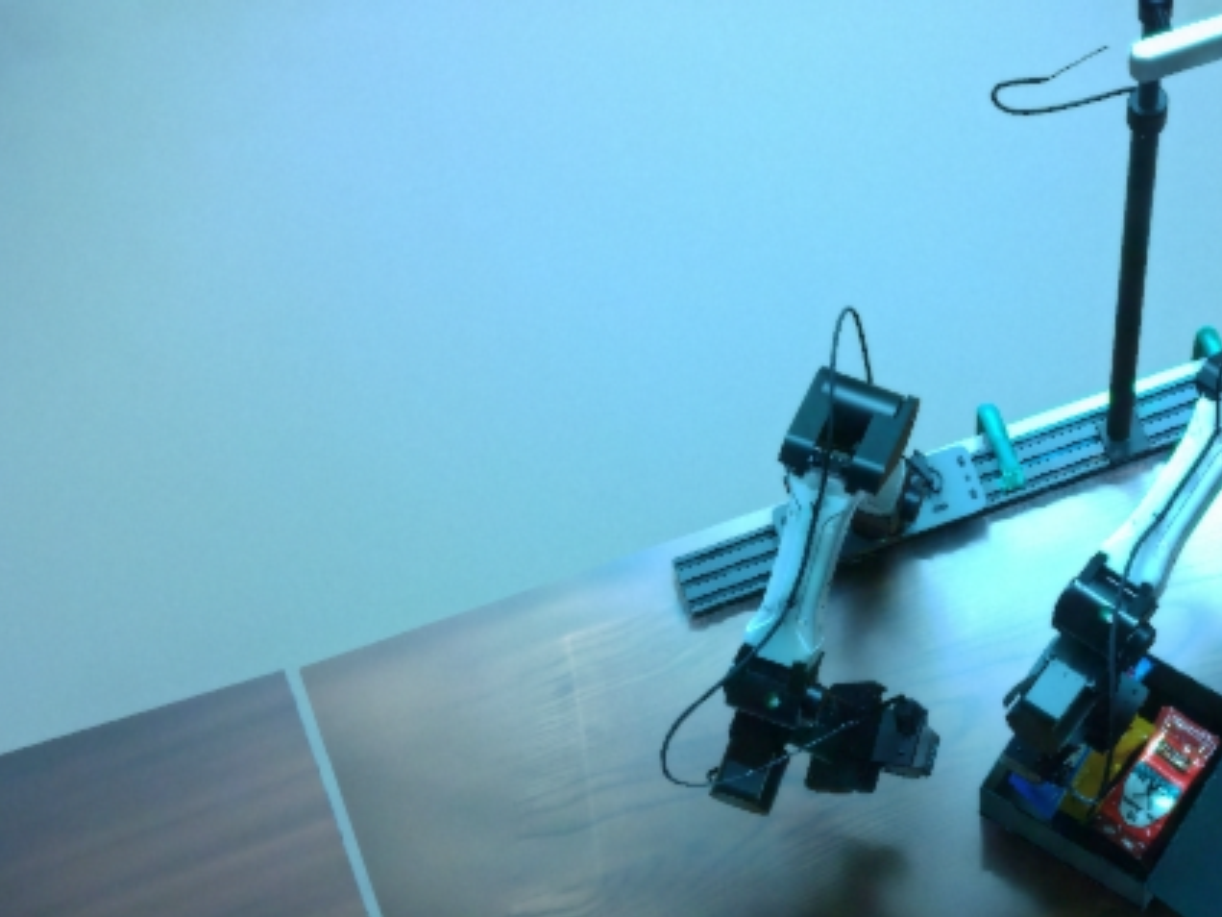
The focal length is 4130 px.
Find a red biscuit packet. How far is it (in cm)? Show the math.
Position in the image: (1139, 834)
Edges: (1109, 854), (1195, 724)
Apparent span = √((1195 − 1109)² + (854 − 724)²) = 156 px
Real span ≈ 14.7 cm
Distance from the camera = focal length × real span ÷ apparent span = 4130 × 14.7 ÷ 156 = 389.2 cm
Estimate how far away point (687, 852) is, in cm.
388.6
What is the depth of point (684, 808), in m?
3.90
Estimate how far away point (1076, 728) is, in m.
3.64
